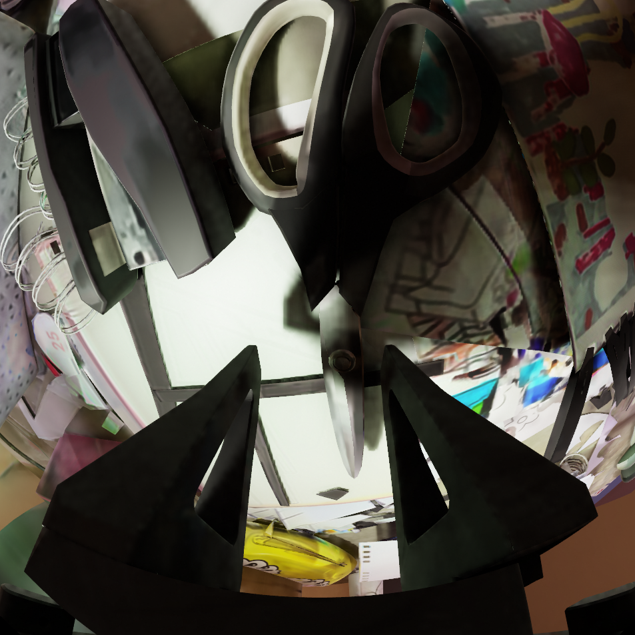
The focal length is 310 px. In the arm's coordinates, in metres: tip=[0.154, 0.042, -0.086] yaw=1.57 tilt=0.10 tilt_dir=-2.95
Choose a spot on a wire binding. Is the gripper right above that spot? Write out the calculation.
Wire binding: at (42, 232)
Spot straight below the gripper: (321, 348)
Gap right in the image ≈ -0.114 m
Gap up in the image ≈ 0.048 m
Image right, in the arm's axes = (cos(yaw), sin(yaw)) = (cos(1.57), sin(1.57)) = (0.001, 1.000)
Image up, in the arm's axes = (-sin(yaw), cos(yaw)) = (-1.000, 0.001)
Move = gap right · image right + gap up · image up = -0.114 · (0.001, 1.000) + 0.048 · (-1.000, 0.001) = (-0.048, -0.114) m
New position = tip + move = (0.154, 0.042) + (-0.048, -0.114) = (0.106, -0.072) m
Distance to move = √((-0.048)² + (-0.114)²) = 0.124 m
Lined up (within 0.02 m)? 0.124 ≥ 0.02, so no
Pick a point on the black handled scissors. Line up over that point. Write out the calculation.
Black handled scissors: at (383, 185)
Spot straight below the gripper: (321, 348)
Gap right in the image ≈ 0.017 m
Gap up in the image ≈ 0.057 m
Image right, in the arm's axes = (cos(yaw), sin(yaw)) = (cos(1.57), sin(1.57)) = (0.001, 1.000)
Image up, in the arm's axes = (-sin(yaw), cos(yaw)) = (-1.000, 0.001)
Move = gap right · image right + gap up · image up = 0.017 · (0.001, 1.000) + 0.057 · (-1.000, 0.001) = (-0.057, 0.017) m
New position = tip + move = (0.154, 0.042) + (-0.057, 0.017) = (0.097, 0.059) m
Distance to move = √((-0.057)² + 0.017²) = 0.059 m
Lined up before the move (within 0.02 m)? 0.059 ≥ 0.02, so no
